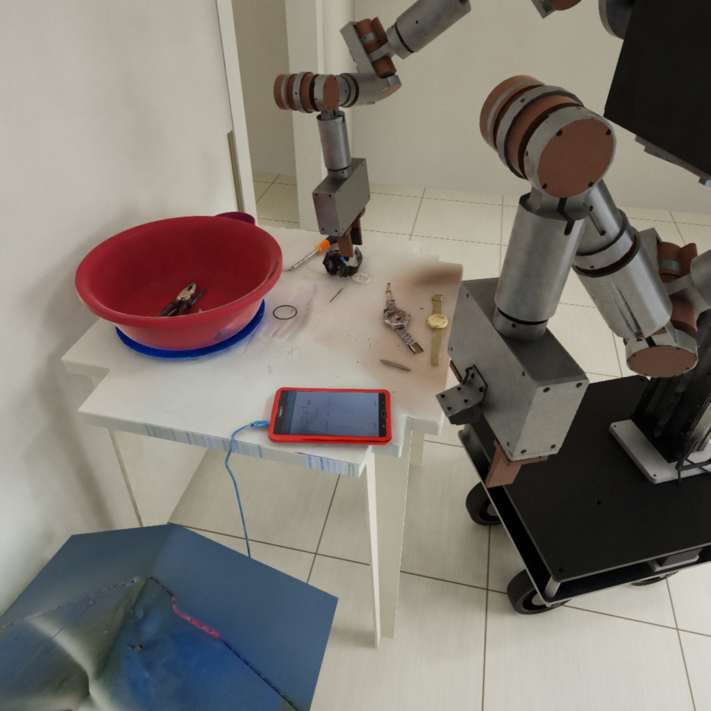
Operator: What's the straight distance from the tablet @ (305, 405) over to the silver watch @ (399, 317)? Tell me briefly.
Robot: roughly 29 centimetres
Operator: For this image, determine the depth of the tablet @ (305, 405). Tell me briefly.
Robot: Looks like 87 centimetres.
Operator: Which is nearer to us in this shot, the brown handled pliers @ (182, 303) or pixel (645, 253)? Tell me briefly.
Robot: Looks like pixel (645, 253).
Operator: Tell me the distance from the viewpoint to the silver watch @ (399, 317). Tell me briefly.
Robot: Looks like 106 centimetres.
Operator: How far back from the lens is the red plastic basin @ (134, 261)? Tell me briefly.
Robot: Roughly 108 centimetres from the viewpoint.
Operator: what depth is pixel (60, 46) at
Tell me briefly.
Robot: It's 91 centimetres away.
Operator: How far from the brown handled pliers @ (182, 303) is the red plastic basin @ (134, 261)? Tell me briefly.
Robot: Approximately 13 centimetres.
